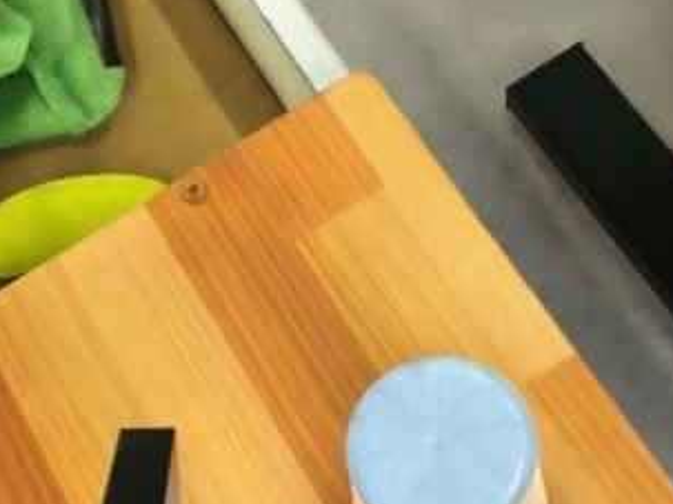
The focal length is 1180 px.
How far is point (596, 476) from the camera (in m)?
0.296
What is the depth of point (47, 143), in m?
0.458
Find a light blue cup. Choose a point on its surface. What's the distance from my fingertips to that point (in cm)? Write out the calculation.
Where the fingertips would meet: at (481, 434), depth ~ 16.9 cm
Light blue cup: at (434, 458), depth ~ 23.7 cm
Ahead = object depth - fingertip depth = 23.7 - 16.9 = 6.8 cm
Right of the fingertips ~ 0.4 cm
Down from the fingertips ~ 0.6 cm
Total distance = sqrt(ahead**2 + right**2 + down**2) = sqrt(6.8**2 + 0.4**2 + 0.6**2) = 6.8 cm
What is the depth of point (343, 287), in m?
0.323
